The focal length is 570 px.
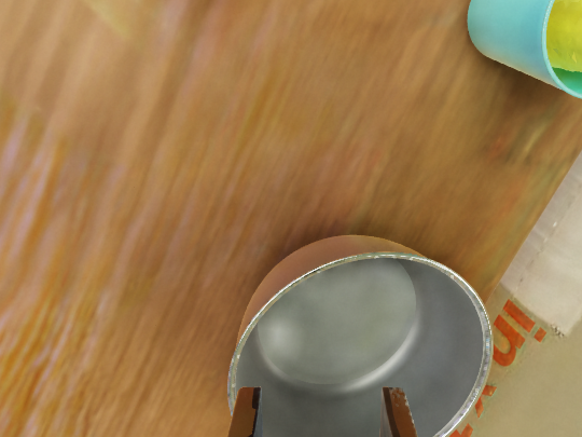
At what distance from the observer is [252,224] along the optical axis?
0.263 meters

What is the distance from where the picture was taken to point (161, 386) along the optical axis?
288 mm

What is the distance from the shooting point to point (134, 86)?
0.231 m

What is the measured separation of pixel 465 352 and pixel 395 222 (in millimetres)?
70

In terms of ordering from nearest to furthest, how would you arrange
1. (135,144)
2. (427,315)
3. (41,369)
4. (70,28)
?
(70,28) → (135,144) → (41,369) → (427,315)

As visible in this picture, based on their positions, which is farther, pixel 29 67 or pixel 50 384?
pixel 50 384

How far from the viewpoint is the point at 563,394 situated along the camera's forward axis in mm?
281

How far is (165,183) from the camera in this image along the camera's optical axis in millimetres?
248

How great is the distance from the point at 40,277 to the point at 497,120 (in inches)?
8.68

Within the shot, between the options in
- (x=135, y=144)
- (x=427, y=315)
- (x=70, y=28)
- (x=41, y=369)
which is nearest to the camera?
(x=70, y=28)

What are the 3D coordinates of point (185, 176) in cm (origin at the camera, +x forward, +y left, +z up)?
(24.9, 4.6, 1.8)

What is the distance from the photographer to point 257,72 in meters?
0.237

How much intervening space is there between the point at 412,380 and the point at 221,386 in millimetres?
99

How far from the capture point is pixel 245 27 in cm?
22.9

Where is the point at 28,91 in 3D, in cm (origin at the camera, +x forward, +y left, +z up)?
(22.5, 10.2, 5.0)

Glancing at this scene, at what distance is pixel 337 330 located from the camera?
0.955 ft

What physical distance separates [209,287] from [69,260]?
0.063m

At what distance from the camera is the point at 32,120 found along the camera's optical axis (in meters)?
0.229

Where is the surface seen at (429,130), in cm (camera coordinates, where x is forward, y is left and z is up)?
(26.0, -6.4, 4.1)

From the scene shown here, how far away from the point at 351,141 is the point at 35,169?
5.31 inches

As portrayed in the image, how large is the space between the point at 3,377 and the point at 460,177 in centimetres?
23.6

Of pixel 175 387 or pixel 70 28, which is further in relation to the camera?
pixel 175 387

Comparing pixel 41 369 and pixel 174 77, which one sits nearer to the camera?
pixel 174 77
